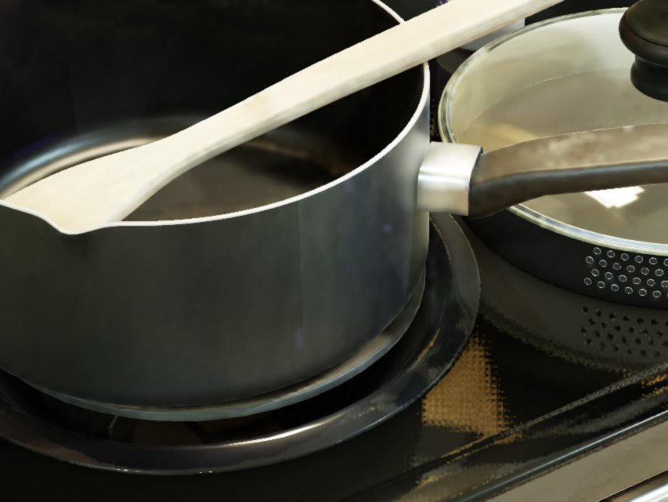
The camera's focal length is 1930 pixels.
What depth does the camera see point (x=136, y=278) at?
Options: 27in | 54in
27in
What depth does the camera see the wooden spoon near (x=88, y=193) at?
Options: 16in | 31in
31in
What depth does the camera see point (x=472, y=265) at?
Options: 66in | 32in
32in
What depth does the camera see point (x=560, y=393) at?
Options: 30in | 65in
30in
What depth does the camera see point (x=590, y=457) at?
Options: 13in | 29in | 19in
29in
What depth does the camera see point (x=7, y=305) at?
Options: 28in | 17in
28in
What's the camera depth reading for point (x=144, y=27)?
Options: 34in | 103in | 71in | 49in
34in
